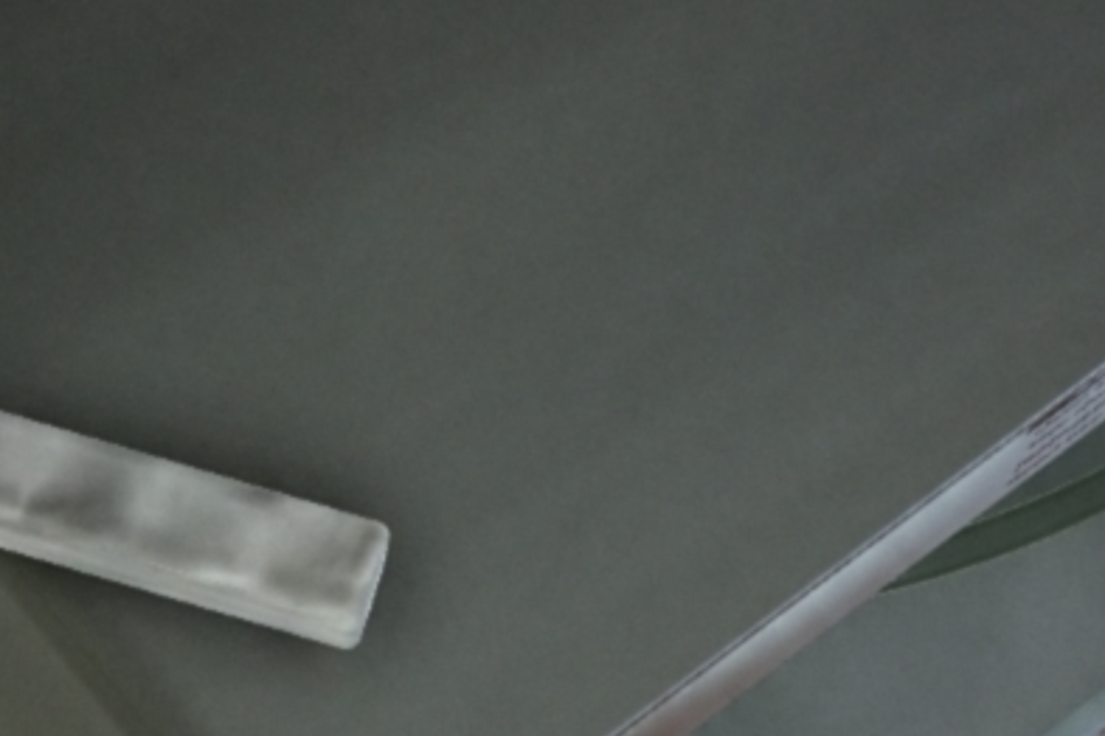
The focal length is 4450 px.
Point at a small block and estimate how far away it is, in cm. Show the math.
Position in the image: (226, 554)
Endpoints: (129, 584), (166, 460)
Size in pixels = sqrt((166 - 129)^2 + (584 - 460)^2) = 129 px
True size: about 1.3 cm
Distance = focal length * true size / size in pixels = 4450 * 1.3 / 129 = 44.8 cm
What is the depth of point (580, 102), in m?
0.47
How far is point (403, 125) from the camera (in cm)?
47.3
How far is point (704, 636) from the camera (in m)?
0.45
